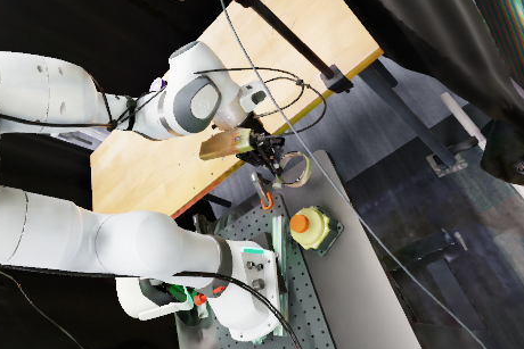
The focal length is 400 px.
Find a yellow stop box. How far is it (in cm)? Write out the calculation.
Pixel: (312, 227)
Edges: (301, 245), (327, 212)
Span in pixels = √((327 − 301)² + (245 − 212)²) = 42 px
True span ≈ 9.2 cm
Distance = focal length × true span ÷ span in pixels = 400 × 9.2 ÷ 42 = 87.6 cm
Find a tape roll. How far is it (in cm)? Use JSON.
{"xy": [305, 172], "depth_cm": 85.6}
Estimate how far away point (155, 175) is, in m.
1.395
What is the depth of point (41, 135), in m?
1.803
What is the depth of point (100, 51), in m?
1.696
